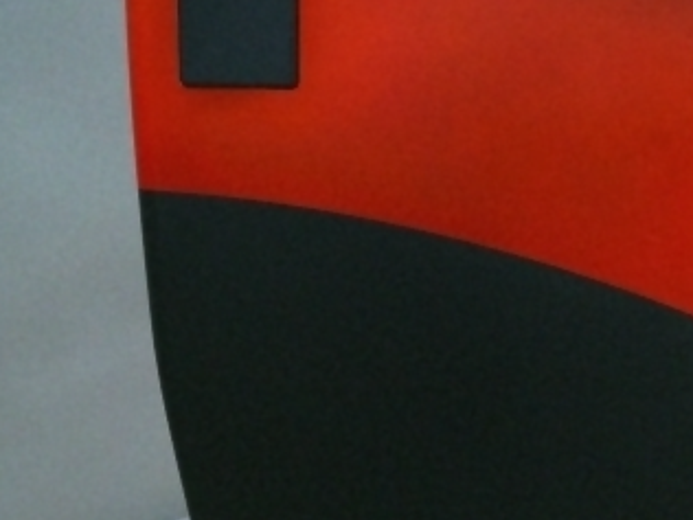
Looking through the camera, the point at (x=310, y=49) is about 7 centimeters away.
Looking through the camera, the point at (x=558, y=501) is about 7 centimeters away.
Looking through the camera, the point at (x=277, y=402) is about 7 centimeters away.
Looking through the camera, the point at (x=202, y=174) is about 7 centimeters away.
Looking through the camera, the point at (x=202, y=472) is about 7 centimeters away.
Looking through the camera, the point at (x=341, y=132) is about 7 centimeters away.
